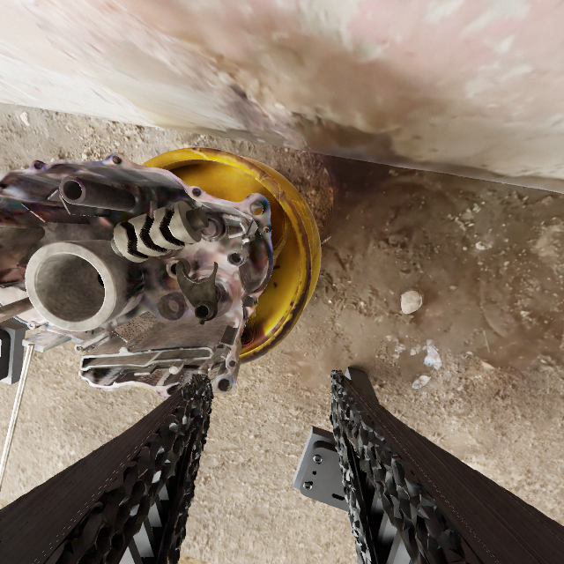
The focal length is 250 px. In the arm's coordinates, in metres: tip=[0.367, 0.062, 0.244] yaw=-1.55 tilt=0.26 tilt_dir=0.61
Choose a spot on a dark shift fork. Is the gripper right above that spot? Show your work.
Dark shift fork: at (205, 294)
Where the gripper would land: (298, 288)
Error right in the picture ≈ -0.084 m
Error up in the picture ≈ 0.004 m
Picture right, in the arm's axes = (cos(yaw), sin(yaw)) = (cos(-1.55), sin(-1.55)) = (0.021, -1.000)
Picture up, in the arm's axes = (-sin(yaw), cos(yaw)) = (1.000, 0.021)
Move = error right × picture right + error up × picture up = -0.084 × (0.021, -1.000) + 0.004 × (1.000, 0.021) = (0.002, 0.084) m
Target = tip + move = (0.367, 0.062) + (0.002, 0.084) = (0.369, 0.146) m
Length of the move = √(0.002² + 0.084²) = 0.084 m
Lined up (within 0.02 m)? 0.084 ≥ 0.02, so no
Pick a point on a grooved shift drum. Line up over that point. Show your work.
Grooved shift drum: at (187, 229)
Where the gripper would land: (298, 288)
Error right in the picture ≈ -0.085 m
Error up in the picture ≈ 0.064 m
Picture right, in the arm's axes = (cos(yaw), sin(yaw)) = (cos(-1.55), sin(-1.55)) = (0.021, -1.000)
Picture up, in the arm's axes = (-sin(yaw), cos(yaw)) = (1.000, 0.021)
Move = error right × picture right + error up × picture up = -0.085 × (0.021, -1.000) + 0.064 × (1.000, 0.021) = (0.062, 0.086) m
Target = tip + move = (0.367, 0.062) + (0.062, 0.086) = (0.429, 0.148) m
Length of the move = √(0.062² + 0.086²) = 0.106 m
Lined up before moving (within 0.02 m)? 0.106 ≥ 0.02, so no
